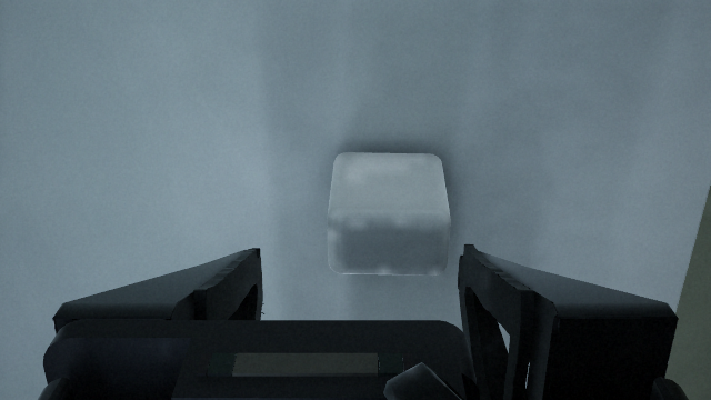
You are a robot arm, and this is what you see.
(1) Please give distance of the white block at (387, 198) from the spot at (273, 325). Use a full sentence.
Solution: The direct distance between the white block at (387, 198) and the spot at (273, 325) works out to 91 mm.
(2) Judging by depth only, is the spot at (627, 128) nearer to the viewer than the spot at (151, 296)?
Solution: No
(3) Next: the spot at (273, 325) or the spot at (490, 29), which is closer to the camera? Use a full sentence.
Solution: Measured from the camera, the closer of the spot at (273, 325) and the spot at (490, 29) is the spot at (273, 325).
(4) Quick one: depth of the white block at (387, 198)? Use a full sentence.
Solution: Seen from the camera, the white block at (387, 198) lies at a depth of 207 mm.
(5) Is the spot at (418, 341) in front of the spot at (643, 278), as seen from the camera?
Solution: Yes
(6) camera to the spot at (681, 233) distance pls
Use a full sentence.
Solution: Measured from the camera, the spot at (681, 233) is 248 mm away.
